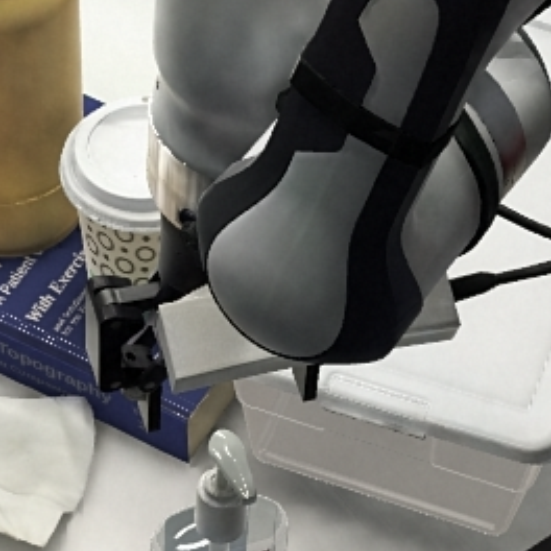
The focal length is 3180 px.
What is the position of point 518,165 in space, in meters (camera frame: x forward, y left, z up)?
(1.345, -0.103, 0.046)

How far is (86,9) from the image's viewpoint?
206.2cm

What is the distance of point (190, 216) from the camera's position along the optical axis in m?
1.427

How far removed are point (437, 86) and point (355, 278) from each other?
109 mm

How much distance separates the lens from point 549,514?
5.989ft

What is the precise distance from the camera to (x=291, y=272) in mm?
1272

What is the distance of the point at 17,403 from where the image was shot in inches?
72.94

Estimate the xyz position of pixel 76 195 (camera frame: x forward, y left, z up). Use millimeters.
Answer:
(1748, 109, 44)

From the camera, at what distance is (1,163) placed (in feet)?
5.924

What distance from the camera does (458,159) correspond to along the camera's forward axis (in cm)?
130.6

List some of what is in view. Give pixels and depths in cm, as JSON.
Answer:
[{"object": "white napkin", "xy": [40, 435], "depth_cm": 183.9}]

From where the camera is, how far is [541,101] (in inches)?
52.97
